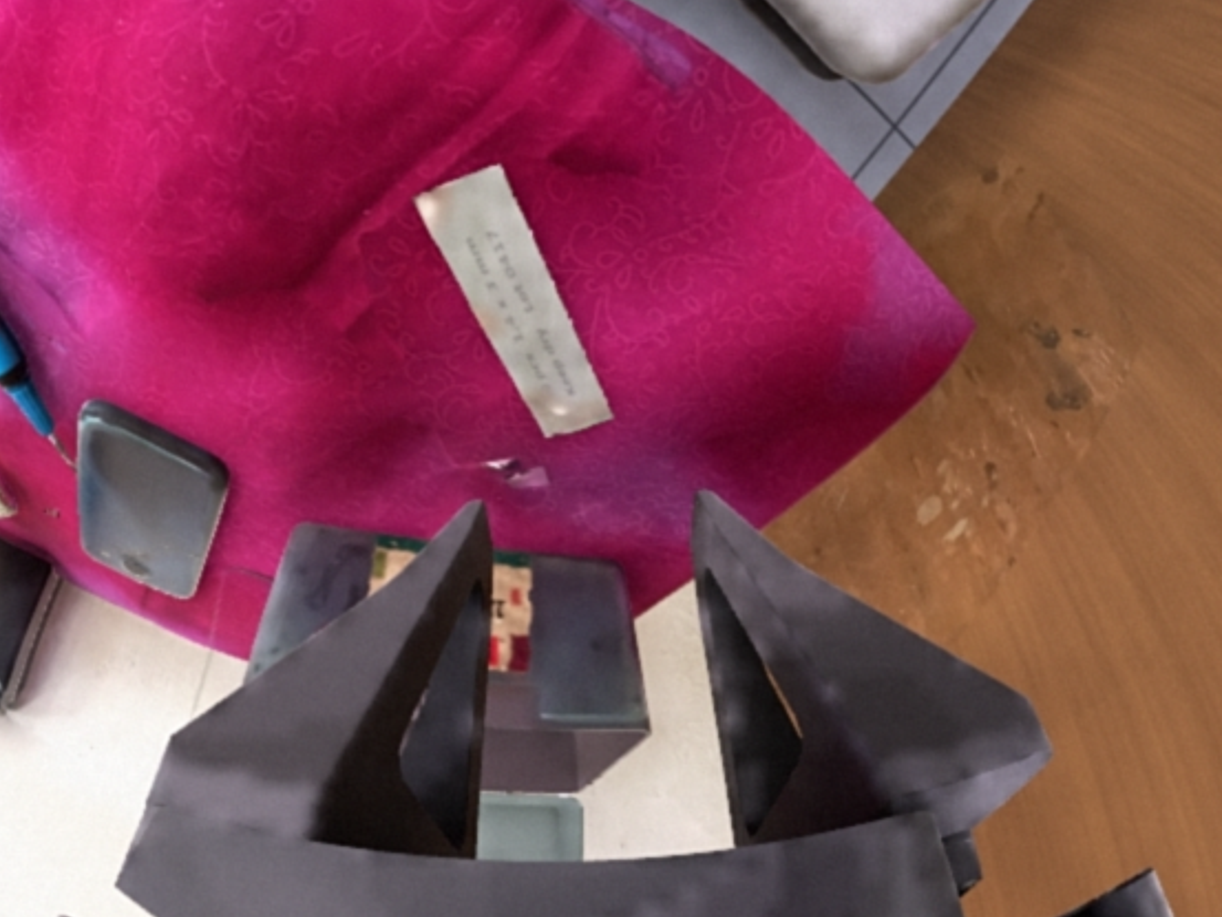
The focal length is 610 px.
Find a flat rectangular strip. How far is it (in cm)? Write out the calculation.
Position in the image: (549, 370)
Edges: (479, 322), (556, 287)
Span in pixels = √((556 - 479)² + (322 - 287)²) = 85 px
Real span ≈ 2.3 cm
Distance = focal length × real span / span in pixels = 610 × 2.3 / 85 = 16.5 cm
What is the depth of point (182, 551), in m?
0.222
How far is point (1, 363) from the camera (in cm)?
14.1
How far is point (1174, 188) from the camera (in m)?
0.272
